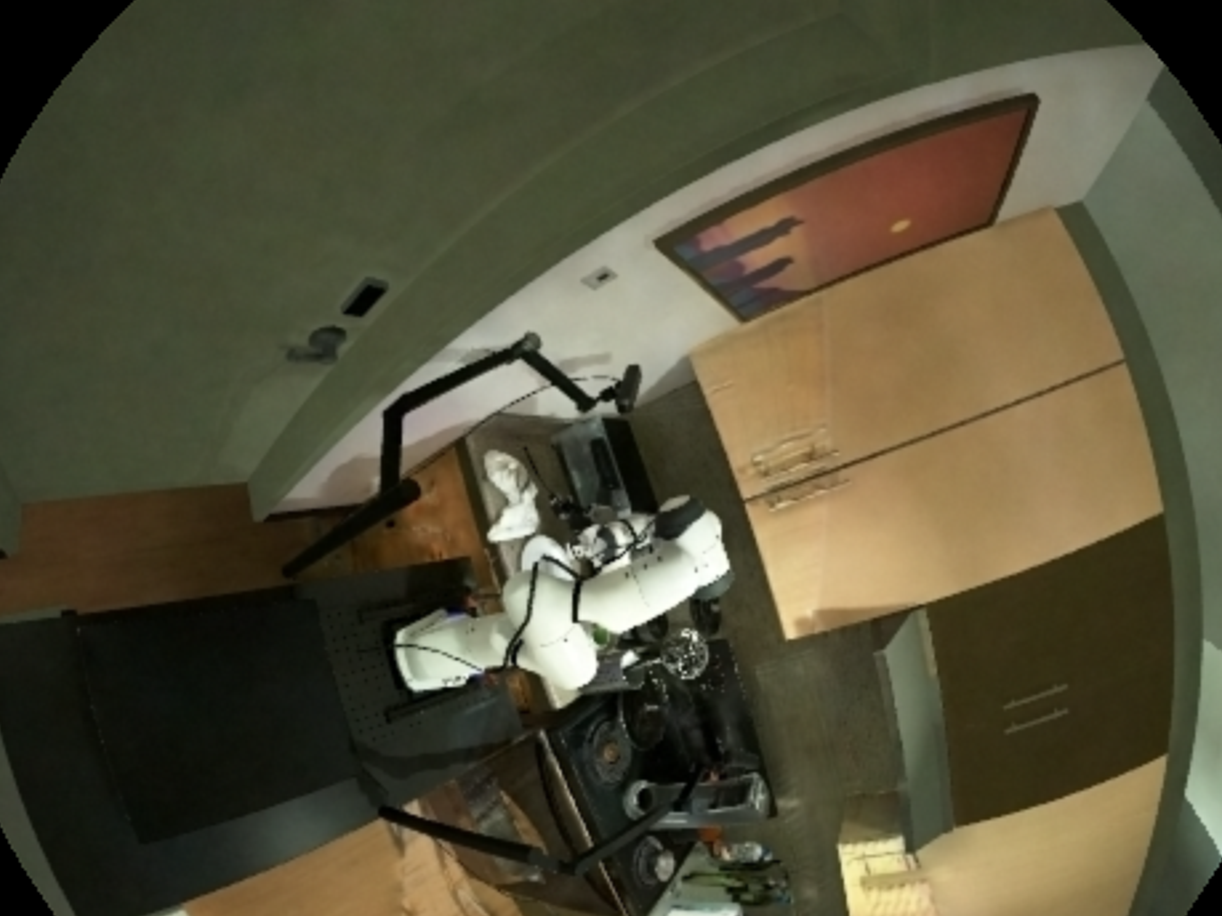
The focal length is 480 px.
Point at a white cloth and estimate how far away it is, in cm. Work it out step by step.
Location: (504, 472)
Endpoints: (511, 455), (514, 537)
Size in the image = √((514 - 511)² + (537 - 455)²) = 82 px
Real size ≈ 23.2 cm
Distance from the camera = focal length × real size / size in the image = 480 × 23.2 / 82 = 135.8 cm
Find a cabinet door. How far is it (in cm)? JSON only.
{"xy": [1042, 451], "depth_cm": 86.2}
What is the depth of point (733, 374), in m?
1.247
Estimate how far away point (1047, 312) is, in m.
0.801
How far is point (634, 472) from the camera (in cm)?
162.0
